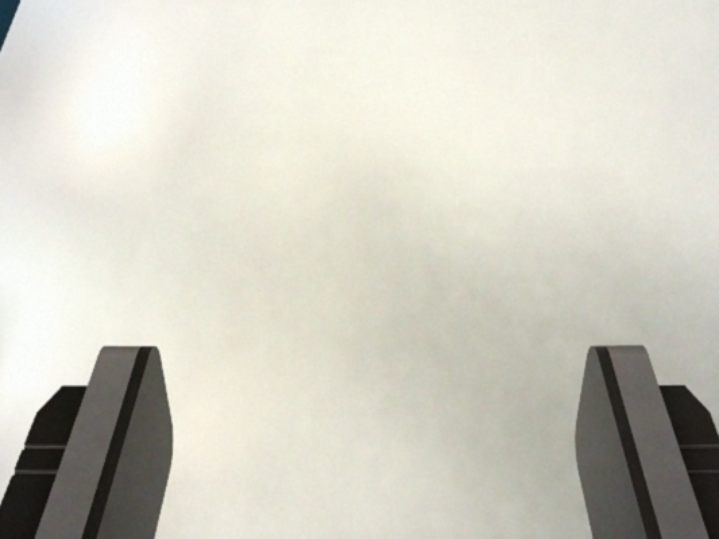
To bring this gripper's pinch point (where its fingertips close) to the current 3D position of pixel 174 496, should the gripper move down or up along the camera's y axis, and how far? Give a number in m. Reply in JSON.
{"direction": "down", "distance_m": 0.063}

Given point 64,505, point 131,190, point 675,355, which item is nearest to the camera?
point 64,505

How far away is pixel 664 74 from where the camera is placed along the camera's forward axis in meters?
0.373

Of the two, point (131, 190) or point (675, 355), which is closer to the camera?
point (675, 355)

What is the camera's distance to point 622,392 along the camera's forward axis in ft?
0.415

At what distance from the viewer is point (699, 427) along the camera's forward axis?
0.417ft

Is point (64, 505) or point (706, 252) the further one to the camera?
point (706, 252)

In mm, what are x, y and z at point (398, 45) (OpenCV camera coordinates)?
(15, -84, 382)

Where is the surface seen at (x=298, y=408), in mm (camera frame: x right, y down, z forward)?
(-22, 50, 370)

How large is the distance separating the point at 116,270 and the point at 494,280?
0.140m

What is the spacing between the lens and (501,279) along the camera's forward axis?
1.214 feet

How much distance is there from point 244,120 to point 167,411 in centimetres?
25.1

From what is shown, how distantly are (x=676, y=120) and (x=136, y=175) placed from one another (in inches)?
7.90

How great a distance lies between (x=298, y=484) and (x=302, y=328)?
0.184 ft

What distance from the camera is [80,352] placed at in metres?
0.382

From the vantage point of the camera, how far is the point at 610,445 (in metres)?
0.125

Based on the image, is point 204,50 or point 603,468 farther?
point 204,50

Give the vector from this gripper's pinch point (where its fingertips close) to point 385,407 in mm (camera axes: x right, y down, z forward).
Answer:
(7, 31, 227)

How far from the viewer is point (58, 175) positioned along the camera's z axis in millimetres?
390

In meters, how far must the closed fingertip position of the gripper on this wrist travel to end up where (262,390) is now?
0.235

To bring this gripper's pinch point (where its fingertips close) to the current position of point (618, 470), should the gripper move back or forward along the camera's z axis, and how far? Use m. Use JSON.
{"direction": "back", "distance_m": 0.020}

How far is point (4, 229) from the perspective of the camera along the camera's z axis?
0.389 metres

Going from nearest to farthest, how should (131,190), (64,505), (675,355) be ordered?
1. (64,505)
2. (675,355)
3. (131,190)

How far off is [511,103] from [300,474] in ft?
0.511

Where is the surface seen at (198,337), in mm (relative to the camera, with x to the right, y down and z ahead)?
(-59, 25, 376)

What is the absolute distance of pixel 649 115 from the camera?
37.2cm
